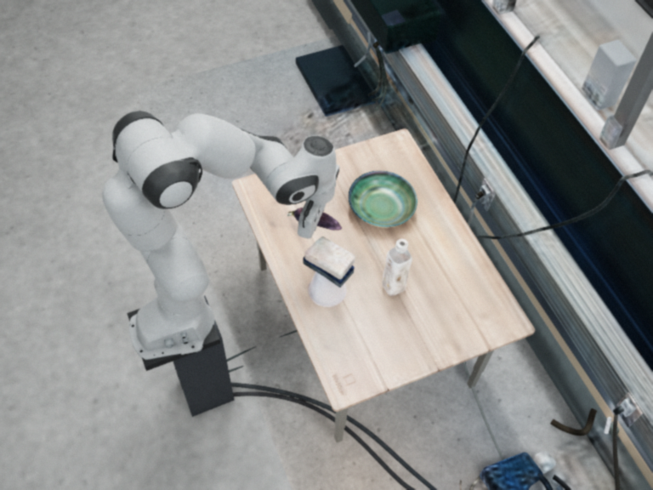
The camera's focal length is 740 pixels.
Question: I need to know which is nearer the camera, the black square slab at (324, 81) or the translucent white cup at (333, 295).
(A) the translucent white cup (B) the black square slab
Answer: (A) the translucent white cup

Question: Measured from the camera, is the dark rectangular block at (319, 270) farther than pixel (178, 263)?
(A) No (B) Yes
Answer: (B) Yes

Question: What distance separates pixel (440, 316) from the camera?
(A) 1.1 m (B) 2.0 m
Answer: (B) 2.0 m

Question: what is distance of the green bowl at (393, 208) to the camera
(A) 2.2 m (B) 1.2 m
Answer: (A) 2.2 m

Question: Along the viewing direction, how far away is the translucent bottle at (402, 264)?
(A) 3.7 m (B) 1.9 m
Answer: (B) 1.9 m

Question: the camera and pixel (195, 341) more than 1.4 m apart?
(A) No (B) Yes
Answer: (B) Yes

Question: What is the direct line distance between the green bowl at (393, 208) and the translucent bottle at (402, 264)?
(A) 0.3 m (B) 0.2 m
Answer: (A) 0.3 m

